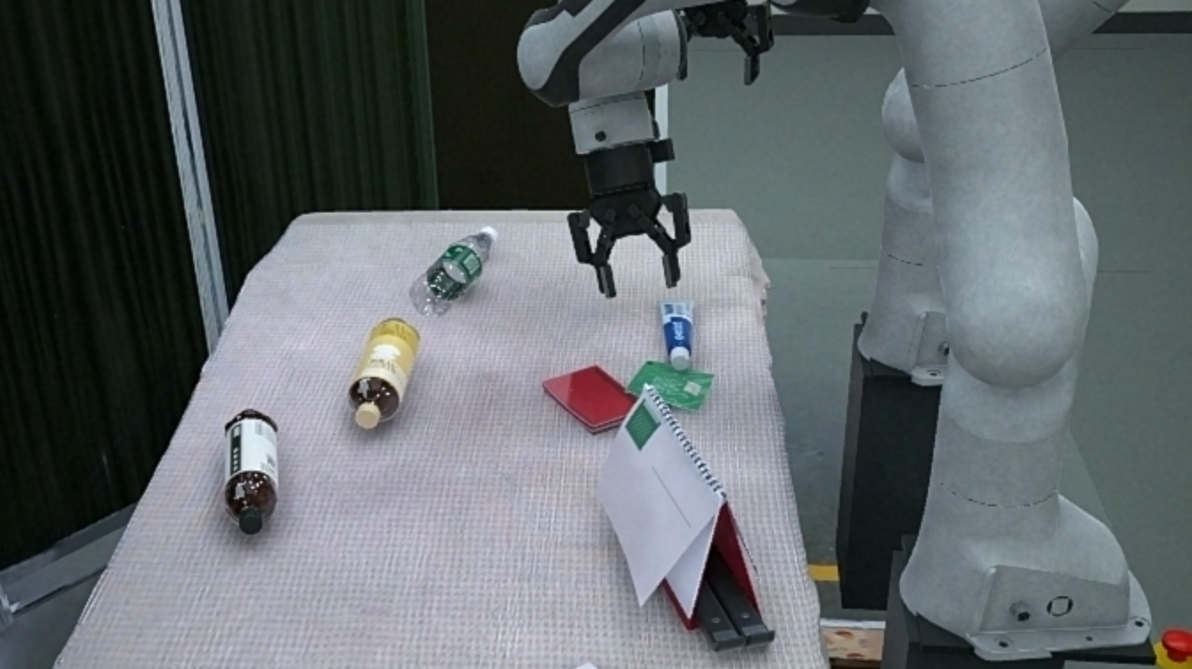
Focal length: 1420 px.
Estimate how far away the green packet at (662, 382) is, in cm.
172.7
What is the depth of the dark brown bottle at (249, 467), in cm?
150.0
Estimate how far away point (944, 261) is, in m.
1.156
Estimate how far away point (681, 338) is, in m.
1.781
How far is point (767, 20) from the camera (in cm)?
178.9
